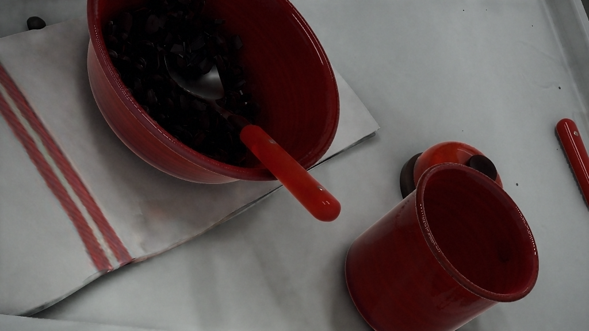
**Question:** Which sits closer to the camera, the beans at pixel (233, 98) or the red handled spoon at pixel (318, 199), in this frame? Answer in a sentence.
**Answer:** Comparing how far the beans at pixel (233, 98) and the red handled spoon at pixel (318, 199) are from the camera, the nearer is the red handled spoon.

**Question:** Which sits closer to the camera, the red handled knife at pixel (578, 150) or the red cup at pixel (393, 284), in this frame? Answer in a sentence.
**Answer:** Comparing how far the red handled knife at pixel (578, 150) and the red cup at pixel (393, 284) are from the camera, the nearer is the red cup.

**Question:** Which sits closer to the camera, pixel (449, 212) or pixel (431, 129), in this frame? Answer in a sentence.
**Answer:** Comparing how far pixel (449, 212) and pixel (431, 129) are from the camera, the nearer is pixel (449, 212).

